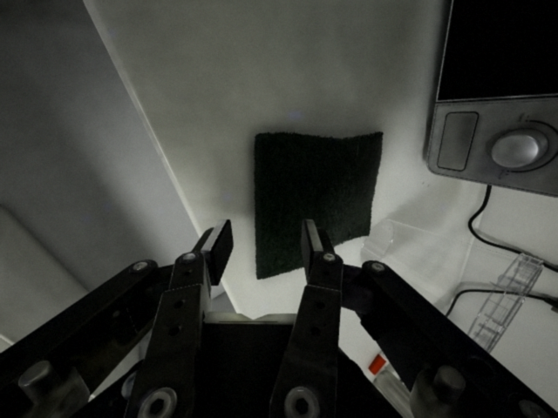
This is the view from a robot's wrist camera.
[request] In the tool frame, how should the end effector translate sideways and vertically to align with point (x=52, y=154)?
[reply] left 24.1 cm, up 3.1 cm
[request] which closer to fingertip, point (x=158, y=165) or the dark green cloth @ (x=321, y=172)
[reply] the dark green cloth
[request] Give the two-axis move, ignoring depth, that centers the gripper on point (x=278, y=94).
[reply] right 0.8 cm, up 8.3 cm
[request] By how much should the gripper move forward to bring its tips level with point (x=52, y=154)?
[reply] 11.6 cm
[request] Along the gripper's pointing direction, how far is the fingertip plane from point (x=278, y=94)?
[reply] 4.5 cm
